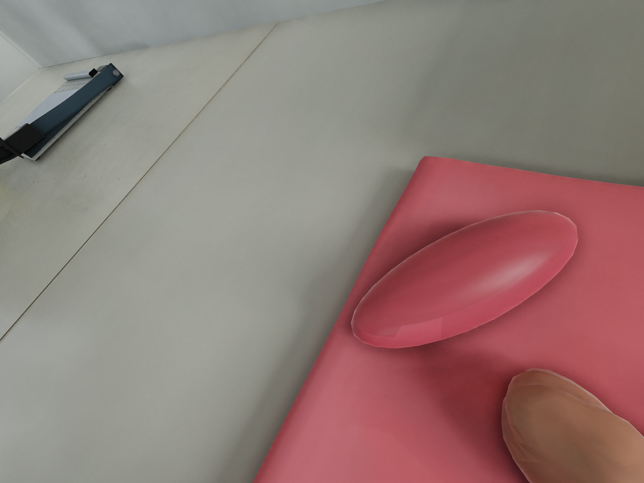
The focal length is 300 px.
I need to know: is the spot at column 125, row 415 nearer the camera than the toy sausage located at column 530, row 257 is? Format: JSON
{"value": false}
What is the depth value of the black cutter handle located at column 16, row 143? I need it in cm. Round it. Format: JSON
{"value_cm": 55}
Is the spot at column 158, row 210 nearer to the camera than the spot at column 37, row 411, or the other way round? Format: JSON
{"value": "spot at column 37, row 411"}
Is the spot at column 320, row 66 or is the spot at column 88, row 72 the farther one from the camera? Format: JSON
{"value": "spot at column 88, row 72"}
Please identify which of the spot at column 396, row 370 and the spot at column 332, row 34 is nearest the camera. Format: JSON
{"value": "spot at column 396, row 370"}
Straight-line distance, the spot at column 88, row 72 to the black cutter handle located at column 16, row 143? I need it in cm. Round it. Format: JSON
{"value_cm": 20}
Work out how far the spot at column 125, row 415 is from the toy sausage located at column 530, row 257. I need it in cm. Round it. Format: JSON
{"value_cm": 26}
